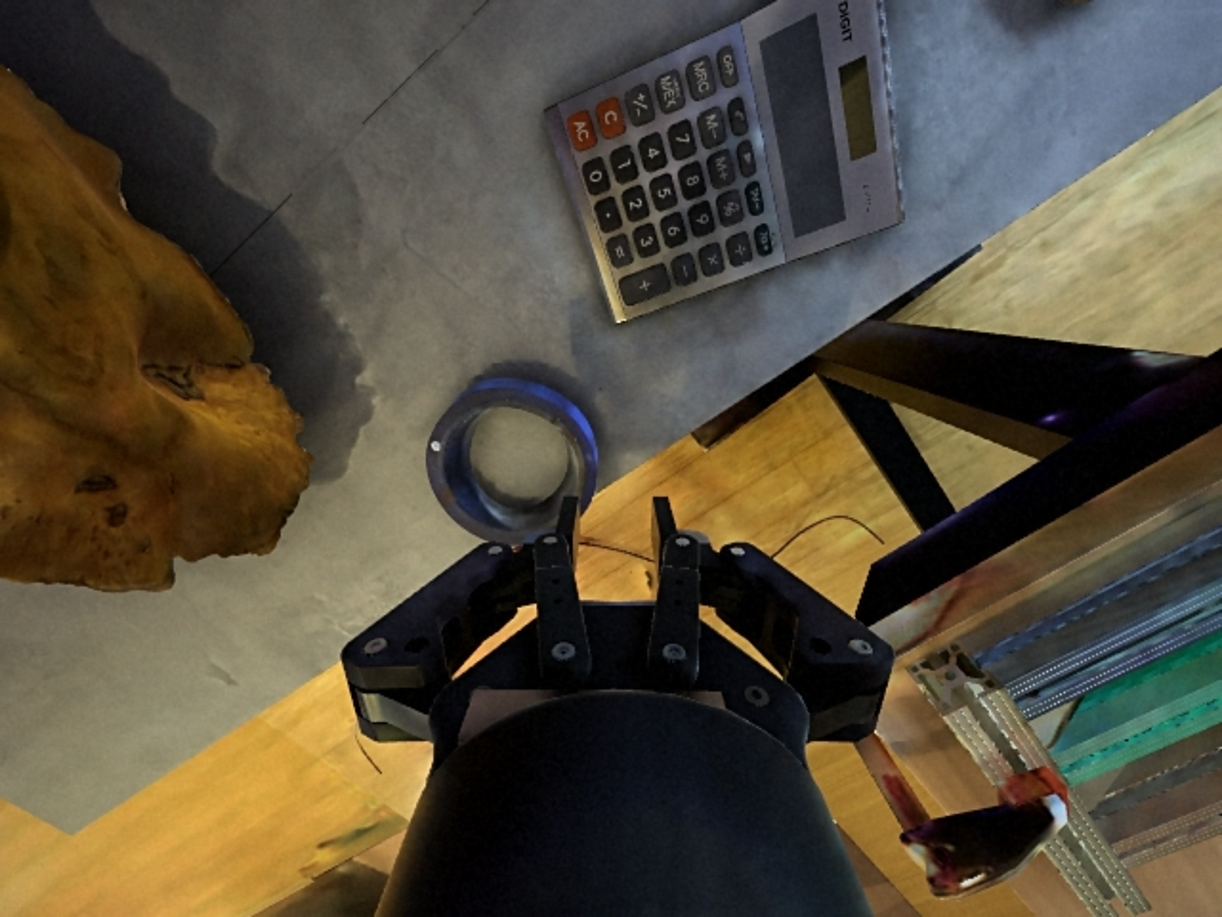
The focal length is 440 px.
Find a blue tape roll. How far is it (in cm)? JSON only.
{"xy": [449, 440], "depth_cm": 24.2}
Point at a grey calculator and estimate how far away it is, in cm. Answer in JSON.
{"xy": [758, 163], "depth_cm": 20.5}
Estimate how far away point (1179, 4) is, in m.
0.196
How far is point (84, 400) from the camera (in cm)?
24.6
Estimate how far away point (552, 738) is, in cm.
6.2
